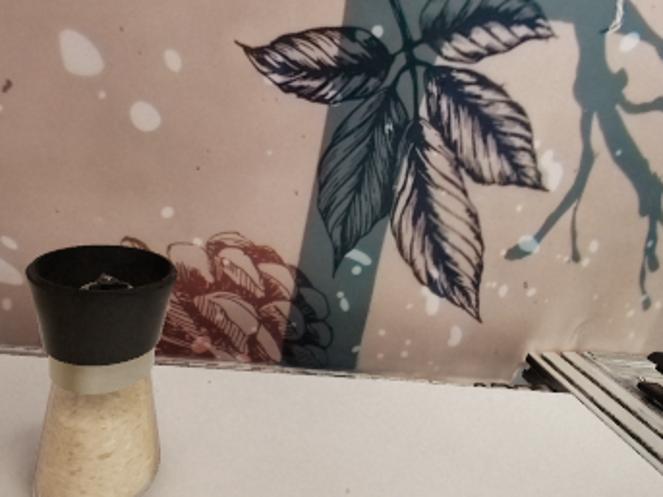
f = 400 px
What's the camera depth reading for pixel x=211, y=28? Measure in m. 0.322
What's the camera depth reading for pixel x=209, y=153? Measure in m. 0.355
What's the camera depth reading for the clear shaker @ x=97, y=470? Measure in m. 0.197
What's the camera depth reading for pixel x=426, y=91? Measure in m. 0.365
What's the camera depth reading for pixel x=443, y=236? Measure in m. 0.420
